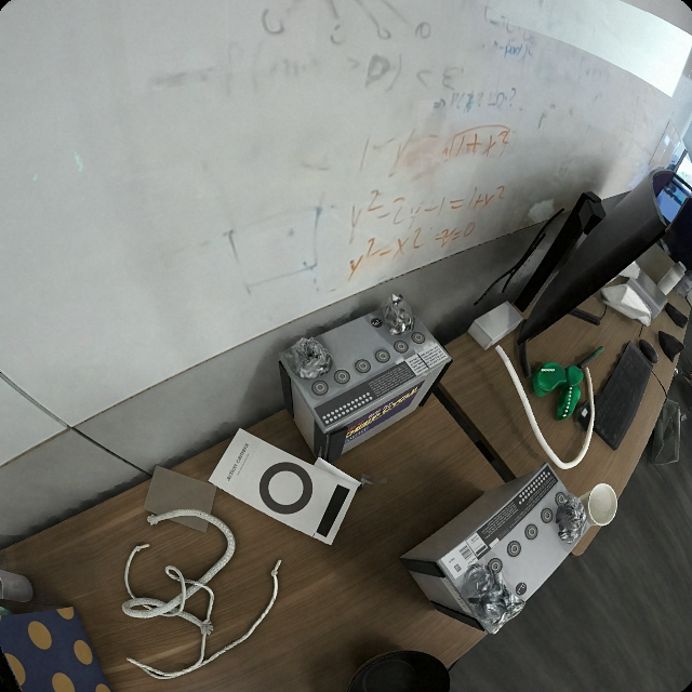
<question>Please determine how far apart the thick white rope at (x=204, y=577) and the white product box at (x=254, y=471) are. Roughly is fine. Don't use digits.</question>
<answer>Twenty-two centimetres.</answer>
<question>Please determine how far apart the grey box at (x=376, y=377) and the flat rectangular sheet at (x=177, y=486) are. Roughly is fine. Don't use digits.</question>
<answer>Forty-three centimetres.</answer>
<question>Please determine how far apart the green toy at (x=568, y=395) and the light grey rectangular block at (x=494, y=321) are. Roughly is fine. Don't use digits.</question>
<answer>Twenty-six centimetres.</answer>
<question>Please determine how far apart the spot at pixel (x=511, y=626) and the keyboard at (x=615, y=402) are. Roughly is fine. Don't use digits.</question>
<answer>Ninety-three centimetres.</answer>
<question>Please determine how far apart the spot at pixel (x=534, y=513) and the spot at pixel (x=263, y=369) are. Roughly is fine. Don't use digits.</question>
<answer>Forty-eight centimetres.</answer>
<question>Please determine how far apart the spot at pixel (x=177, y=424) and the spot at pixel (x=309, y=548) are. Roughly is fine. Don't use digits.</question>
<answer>Thirty-one centimetres.</answer>
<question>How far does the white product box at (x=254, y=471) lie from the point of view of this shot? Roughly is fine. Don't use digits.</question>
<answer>Fifty-two centimetres.</answer>
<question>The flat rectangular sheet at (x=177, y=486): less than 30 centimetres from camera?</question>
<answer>Nope.</answer>
